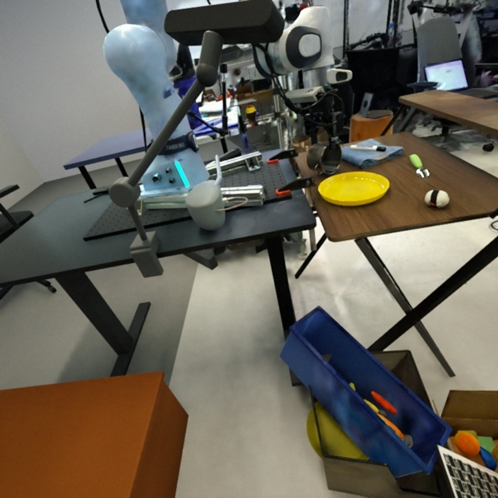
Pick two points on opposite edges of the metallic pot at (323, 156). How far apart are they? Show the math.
Real size ≈ 11.5 cm
Edges: (306, 160), (342, 157)
Size in the image = √((342 − 306)² + (160 − 157)²) = 36 px
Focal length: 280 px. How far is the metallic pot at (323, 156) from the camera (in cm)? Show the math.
Distance from the camera = focal length × real size ÷ size in the image = 280 × 11.5 ÷ 36 = 89.4 cm
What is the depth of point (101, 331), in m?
1.225
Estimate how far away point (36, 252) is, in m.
0.814
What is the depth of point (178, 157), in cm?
77.2
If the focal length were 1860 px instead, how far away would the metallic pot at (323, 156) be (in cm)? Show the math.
Distance from the camera = focal length × real size ÷ size in the image = 1860 × 11.5 ÷ 36 = 594.2 cm
